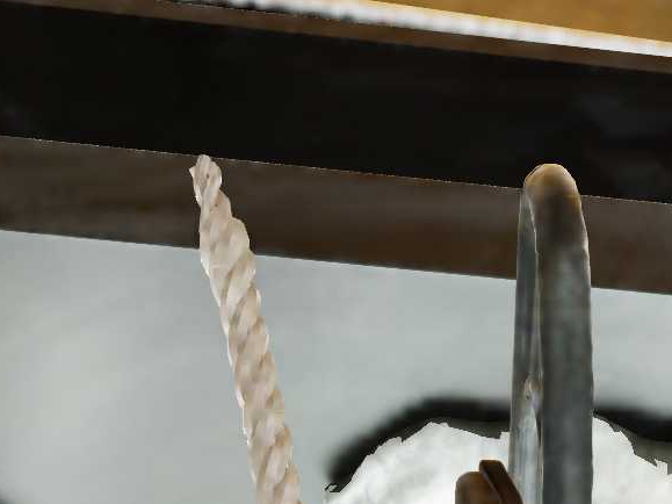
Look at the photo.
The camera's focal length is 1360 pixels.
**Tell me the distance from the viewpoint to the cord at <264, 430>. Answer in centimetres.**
Close to 34.6 cm.

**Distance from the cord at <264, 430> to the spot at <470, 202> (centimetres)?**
roughly 19.3 cm

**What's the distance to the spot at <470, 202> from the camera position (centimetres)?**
51.4 cm from the camera.

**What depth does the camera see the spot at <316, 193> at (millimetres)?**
Its depth is about 507 mm.

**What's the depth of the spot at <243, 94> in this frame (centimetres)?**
It's 72.3 cm away.

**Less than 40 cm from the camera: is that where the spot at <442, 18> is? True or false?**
False.

